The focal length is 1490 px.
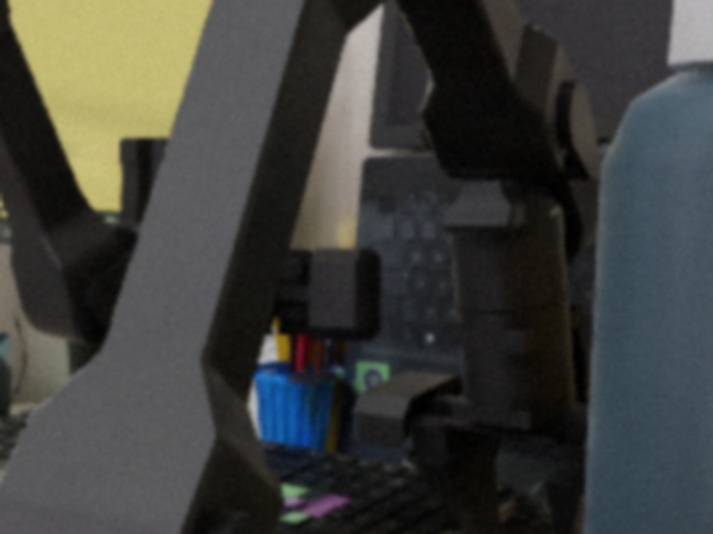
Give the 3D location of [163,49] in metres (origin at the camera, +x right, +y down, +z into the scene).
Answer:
(-0.144, -0.164, 1.115)

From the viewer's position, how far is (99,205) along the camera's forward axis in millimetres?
1118

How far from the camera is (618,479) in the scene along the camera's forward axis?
1.668 ft

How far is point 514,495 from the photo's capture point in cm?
92.4

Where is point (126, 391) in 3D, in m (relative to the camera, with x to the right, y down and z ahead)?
(-0.069, 0.038, 0.445)

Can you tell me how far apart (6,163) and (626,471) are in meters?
0.469

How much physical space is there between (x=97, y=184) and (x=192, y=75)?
629 millimetres

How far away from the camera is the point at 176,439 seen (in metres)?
0.428

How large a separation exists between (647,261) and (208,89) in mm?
152

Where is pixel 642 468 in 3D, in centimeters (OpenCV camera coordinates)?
(9.1, 6.6, 49.9)

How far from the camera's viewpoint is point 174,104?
1113 mm

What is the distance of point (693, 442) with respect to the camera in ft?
1.593

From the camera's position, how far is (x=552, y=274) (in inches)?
30.84

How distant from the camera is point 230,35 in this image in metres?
0.509

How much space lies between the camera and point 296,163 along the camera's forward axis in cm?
50.1
